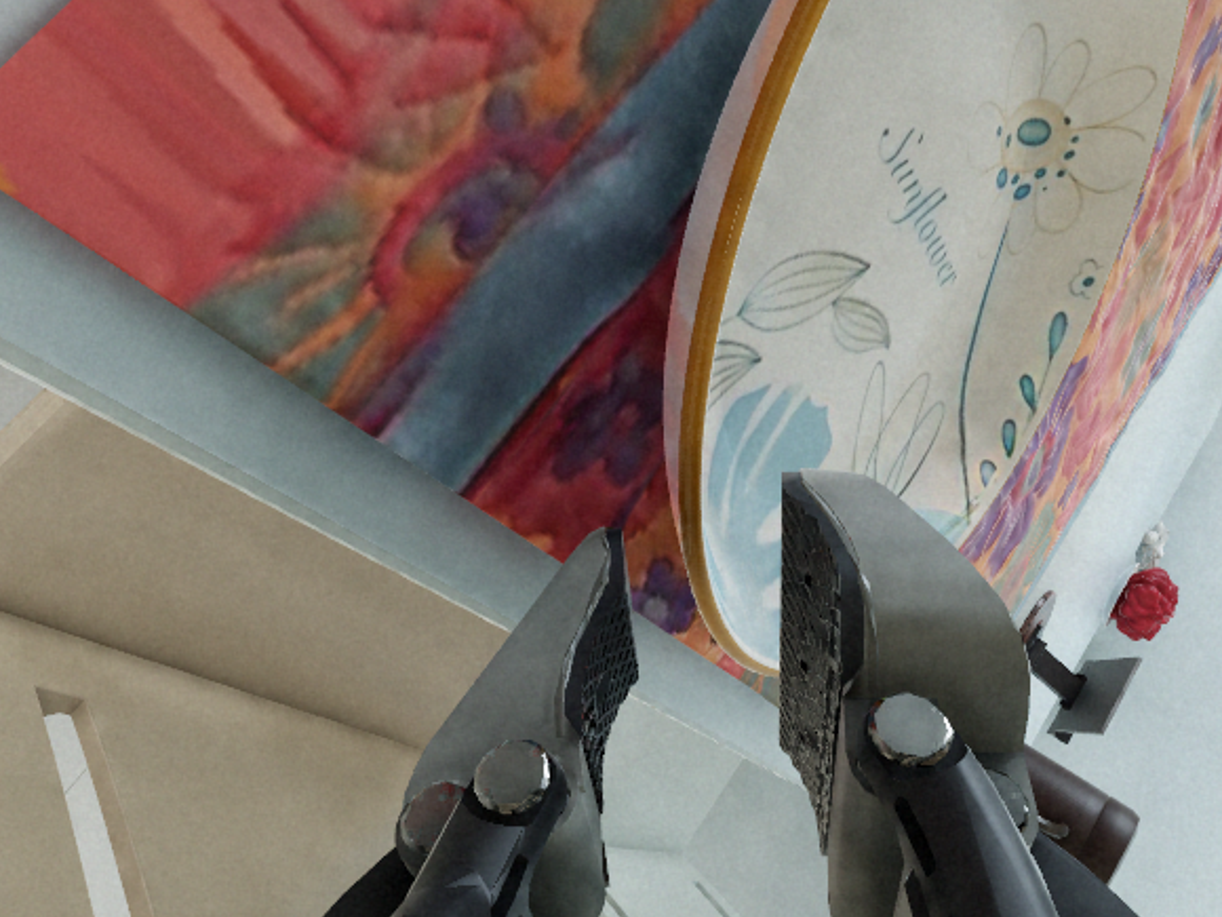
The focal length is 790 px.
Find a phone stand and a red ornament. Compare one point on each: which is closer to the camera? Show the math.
Phone stand: pixel (1100, 684), depth ≈ 64.9 cm
Red ornament: pixel (1147, 610), depth ≈ 106.4 cm
Depths: 64.9 < 106.4
Answer: phone stand
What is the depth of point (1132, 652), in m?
1.163
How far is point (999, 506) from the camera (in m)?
0.398
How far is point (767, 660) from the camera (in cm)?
17.3
